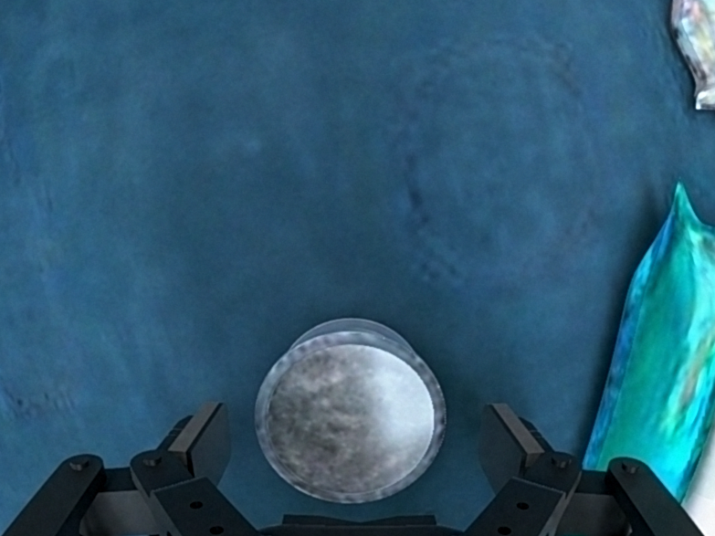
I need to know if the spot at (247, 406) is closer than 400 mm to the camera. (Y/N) Y
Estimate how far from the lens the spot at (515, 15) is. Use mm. ~150 mm
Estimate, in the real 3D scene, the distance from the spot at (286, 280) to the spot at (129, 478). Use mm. ~88 mm
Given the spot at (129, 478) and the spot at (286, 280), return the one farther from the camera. the spot at (286, 280)
